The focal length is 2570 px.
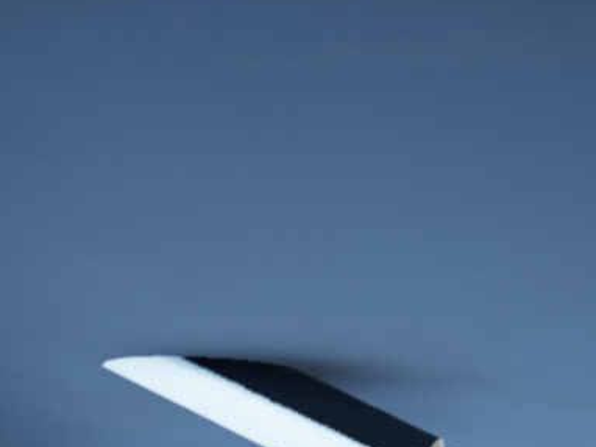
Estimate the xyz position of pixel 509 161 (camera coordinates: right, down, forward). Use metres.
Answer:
(0.041, -0.012, 0.492)

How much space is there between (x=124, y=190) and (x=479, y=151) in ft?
0.26

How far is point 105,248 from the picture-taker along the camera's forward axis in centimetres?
56.0

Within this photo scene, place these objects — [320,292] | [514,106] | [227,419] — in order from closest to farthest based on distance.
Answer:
1. [514,106]
2. [320,292]
3. [227,419]

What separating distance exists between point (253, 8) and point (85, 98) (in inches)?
2.22

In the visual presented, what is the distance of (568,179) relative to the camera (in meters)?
0.50

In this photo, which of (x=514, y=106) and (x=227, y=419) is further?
(x=227, y=419)

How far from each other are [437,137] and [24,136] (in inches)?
3.22

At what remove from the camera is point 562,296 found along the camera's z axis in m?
0.56

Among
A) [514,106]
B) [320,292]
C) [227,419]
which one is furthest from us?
[227,419]

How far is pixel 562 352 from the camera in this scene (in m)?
0.60

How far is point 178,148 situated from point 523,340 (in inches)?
5.01

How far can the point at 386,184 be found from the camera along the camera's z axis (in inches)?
20.05

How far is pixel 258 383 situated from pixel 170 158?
0.428 feet

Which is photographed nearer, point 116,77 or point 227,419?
point 116,77

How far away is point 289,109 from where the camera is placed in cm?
47.8

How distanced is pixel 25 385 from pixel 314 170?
0.19 metres

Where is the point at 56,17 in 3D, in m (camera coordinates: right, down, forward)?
(-0.042, -0.036, 0.448)

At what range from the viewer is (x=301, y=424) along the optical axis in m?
0.62

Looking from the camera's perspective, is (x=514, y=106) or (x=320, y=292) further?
(x=320, y=292)

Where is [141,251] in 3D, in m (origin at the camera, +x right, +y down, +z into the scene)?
(-0.034, 0.006, 0.560)

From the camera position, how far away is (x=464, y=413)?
0.66 metres

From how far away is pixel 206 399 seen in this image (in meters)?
0.63
